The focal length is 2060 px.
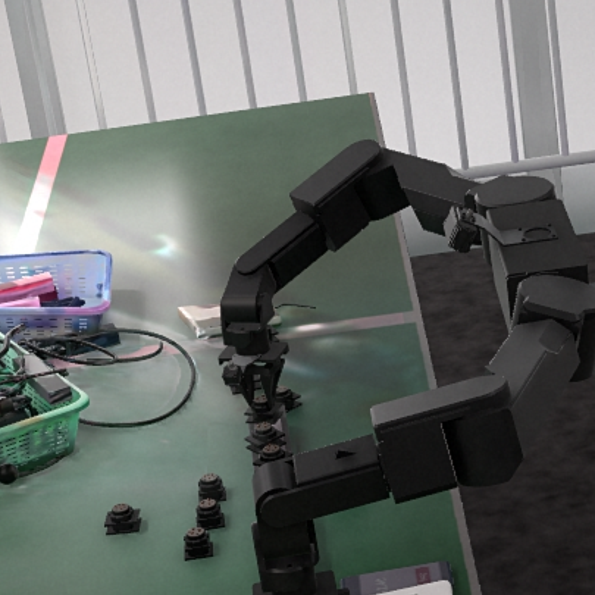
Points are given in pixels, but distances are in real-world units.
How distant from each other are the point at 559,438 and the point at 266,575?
8.320 feet

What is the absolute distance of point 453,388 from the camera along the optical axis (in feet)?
7.99

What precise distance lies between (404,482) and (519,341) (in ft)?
1.01

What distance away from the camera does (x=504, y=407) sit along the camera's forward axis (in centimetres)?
237.9

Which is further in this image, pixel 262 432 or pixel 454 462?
pixel 262 432

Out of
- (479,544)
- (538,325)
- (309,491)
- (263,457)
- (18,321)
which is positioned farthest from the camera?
(479,544)

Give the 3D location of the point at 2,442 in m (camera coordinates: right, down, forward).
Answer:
(-0.484, 0.239, 3.375)

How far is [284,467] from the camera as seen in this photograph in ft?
8.02

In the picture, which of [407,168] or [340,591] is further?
[407,168]

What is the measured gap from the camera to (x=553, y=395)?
253.6 cm

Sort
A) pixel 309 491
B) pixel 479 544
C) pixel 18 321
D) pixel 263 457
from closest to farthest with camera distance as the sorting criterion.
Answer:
pixel 309 491
pixel 263 457
pixel 18 321
pixel 479 544

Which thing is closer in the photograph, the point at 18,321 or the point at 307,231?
the point at 307,231

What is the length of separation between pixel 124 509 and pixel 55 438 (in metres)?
0.29

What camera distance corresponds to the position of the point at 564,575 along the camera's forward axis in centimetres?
434.2

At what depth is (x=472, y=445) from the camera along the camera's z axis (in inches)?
93.88

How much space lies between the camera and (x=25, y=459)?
3.47m

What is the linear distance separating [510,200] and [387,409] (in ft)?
2.36

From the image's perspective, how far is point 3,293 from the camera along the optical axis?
3983mm

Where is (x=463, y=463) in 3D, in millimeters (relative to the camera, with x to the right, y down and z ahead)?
(193, 193, 2402)

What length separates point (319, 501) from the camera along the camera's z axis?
7.901 feet

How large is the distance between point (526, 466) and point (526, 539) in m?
0.34

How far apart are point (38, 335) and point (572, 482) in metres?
1.43

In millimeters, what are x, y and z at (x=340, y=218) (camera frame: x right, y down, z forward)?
(69, -128, 3337)
